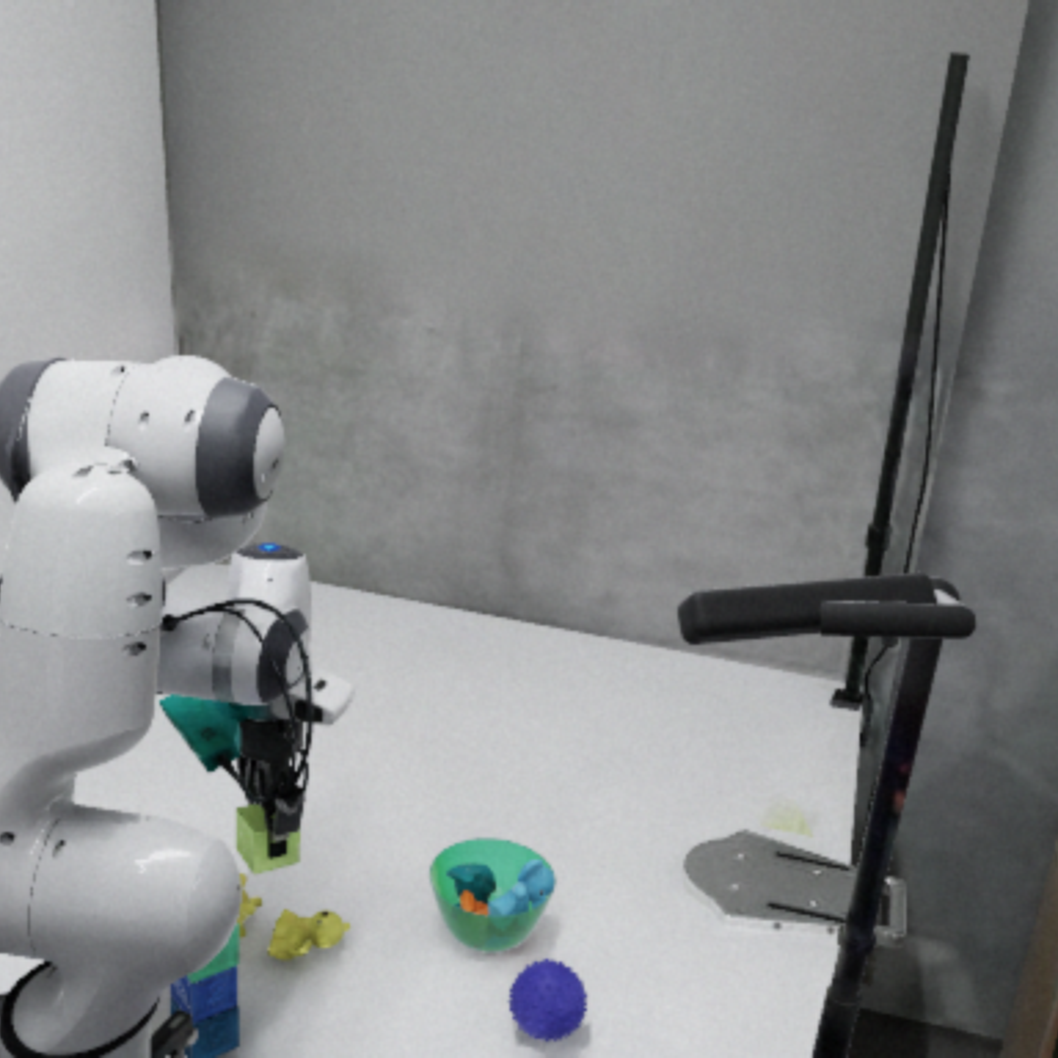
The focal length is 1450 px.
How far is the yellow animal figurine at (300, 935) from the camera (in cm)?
167.5
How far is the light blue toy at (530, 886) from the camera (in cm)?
169.2
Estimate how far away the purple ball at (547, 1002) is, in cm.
150.4
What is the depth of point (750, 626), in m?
0.90
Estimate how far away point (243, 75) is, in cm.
230.4
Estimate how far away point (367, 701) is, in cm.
223.8
